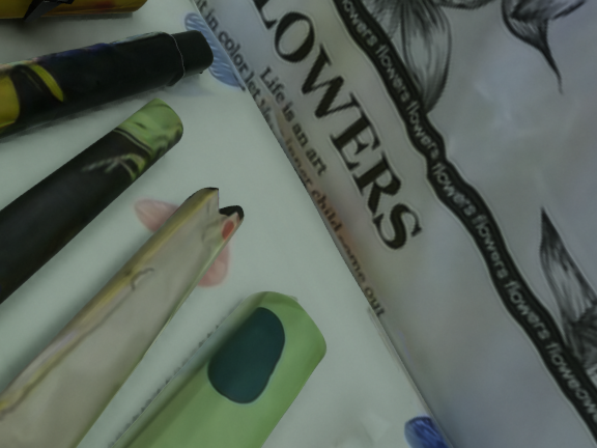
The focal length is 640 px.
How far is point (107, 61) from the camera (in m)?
0.454
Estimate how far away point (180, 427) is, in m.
0.357
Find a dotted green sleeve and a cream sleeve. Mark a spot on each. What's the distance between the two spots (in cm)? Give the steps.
Dotted green sleeve: pixel (250, 358), depth ≈ 40.9 cm
Cream sleeve: pixel (183, 250), depth ≈ 40.7 cm
Offset in the image plane ≈ 8.1 cm
Depth offset = 40.9 - 40.7 = 0.2 cm
Distance = √(offset in the image plane² + depth offset²) = √(8.1² + 0.2²) = 8.1 cm
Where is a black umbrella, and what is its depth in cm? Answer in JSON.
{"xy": [22, 225], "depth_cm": 35.9}
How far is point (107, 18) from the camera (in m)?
0.541
